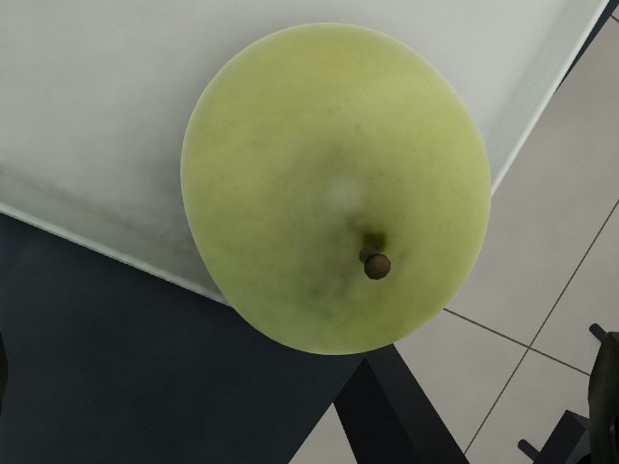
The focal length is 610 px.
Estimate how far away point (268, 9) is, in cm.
17.4
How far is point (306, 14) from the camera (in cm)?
17.7
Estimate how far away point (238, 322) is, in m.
0.20
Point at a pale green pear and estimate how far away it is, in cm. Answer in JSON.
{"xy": [306, 188], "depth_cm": 11.1}
